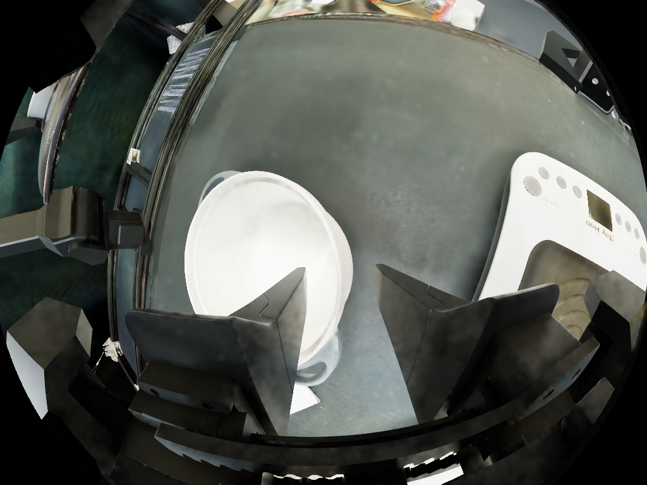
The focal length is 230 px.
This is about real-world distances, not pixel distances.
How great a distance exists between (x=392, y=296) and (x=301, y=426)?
0.195m

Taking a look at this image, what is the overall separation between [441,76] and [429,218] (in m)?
0.115

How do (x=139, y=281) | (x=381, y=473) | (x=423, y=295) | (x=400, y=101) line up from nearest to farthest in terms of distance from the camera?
(x=381, y=473)
(x=423, y=295)
(x=400, y=101)
(x=139, y=281)

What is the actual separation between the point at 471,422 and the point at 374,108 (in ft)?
0.600

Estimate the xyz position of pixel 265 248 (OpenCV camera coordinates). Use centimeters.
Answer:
(-4.7, 0.5, 18.4)

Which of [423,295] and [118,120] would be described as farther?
[118,120]

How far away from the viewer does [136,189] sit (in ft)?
1.007

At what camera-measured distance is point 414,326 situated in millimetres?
66

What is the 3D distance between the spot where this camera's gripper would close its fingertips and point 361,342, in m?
0.077

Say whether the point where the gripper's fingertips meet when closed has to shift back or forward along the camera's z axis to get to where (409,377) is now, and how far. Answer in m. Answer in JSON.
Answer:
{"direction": "back", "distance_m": 0.041}

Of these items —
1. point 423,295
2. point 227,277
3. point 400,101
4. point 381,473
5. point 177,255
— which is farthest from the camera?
point 177,255

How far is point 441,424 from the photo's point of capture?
33 millimetres

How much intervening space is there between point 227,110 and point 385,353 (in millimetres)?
280

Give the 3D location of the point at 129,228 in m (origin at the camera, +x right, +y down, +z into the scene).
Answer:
(-0.258, -0.018, 0.230)

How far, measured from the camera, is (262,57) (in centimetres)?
19.5

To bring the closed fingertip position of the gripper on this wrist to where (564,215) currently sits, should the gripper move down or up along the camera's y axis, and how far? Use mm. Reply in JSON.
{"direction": "up", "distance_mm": 31}

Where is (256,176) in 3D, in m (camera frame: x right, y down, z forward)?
(-0.038, -0.038, 0.125)

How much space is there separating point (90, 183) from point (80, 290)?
242 millimetres

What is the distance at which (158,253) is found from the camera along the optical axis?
0.266 metres

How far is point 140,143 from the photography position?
0.308 m

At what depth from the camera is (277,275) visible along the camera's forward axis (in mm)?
180

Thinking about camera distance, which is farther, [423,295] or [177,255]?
[177,255]

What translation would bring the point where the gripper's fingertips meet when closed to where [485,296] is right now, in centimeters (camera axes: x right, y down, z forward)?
(7.6, 1.2, -1.3)

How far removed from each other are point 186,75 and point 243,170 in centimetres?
26.5

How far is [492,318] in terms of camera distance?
3.5 cm

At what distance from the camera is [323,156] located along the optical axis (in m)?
0.167
